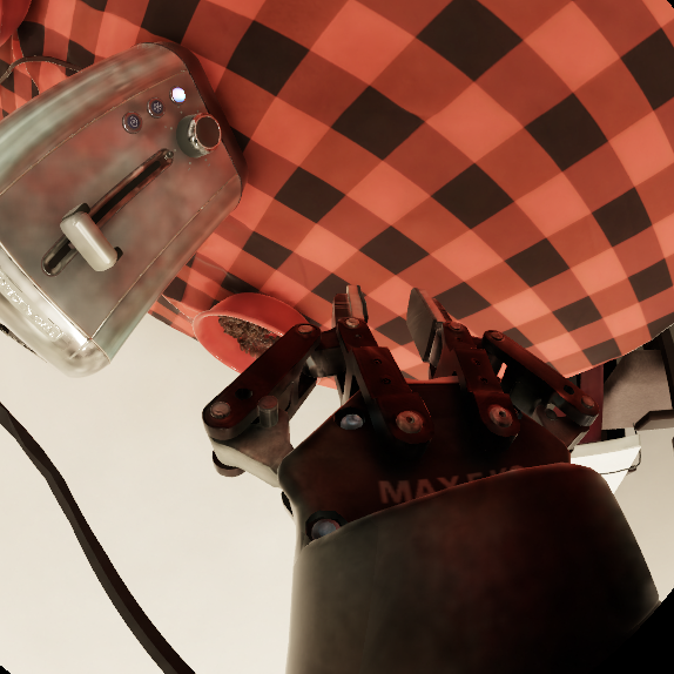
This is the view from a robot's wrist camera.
Advance the TCP 4 cm along its approach direction: would it remain short of the power cord at (58, 61)? Answer in JSON.
Answer: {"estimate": true}
What translation of the gripper, in its own frame, lands the fingertips on the spot at (395, 310)? I need it in centimeters. Answer in JSON. Positive means right and up and forward.
Answer: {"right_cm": 4, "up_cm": -7, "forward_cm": 12}
Estimate the vertical offset, in the tool frame, from the end-effector axis to the silver toaster at (141, 128). I need it in centimeters. Answer in JSON. Positive means up.
Answer: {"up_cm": 9}
How far to the side of the end effector does the power cord at (58, 61) lie? I need it in centimeters. Answer in JSON. Count right as positive.
Answer: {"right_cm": -27}
On which side, left or right, of the fingers is the red bowl at (280, 316)? Answer in JSON.
Answer: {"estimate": "left"}
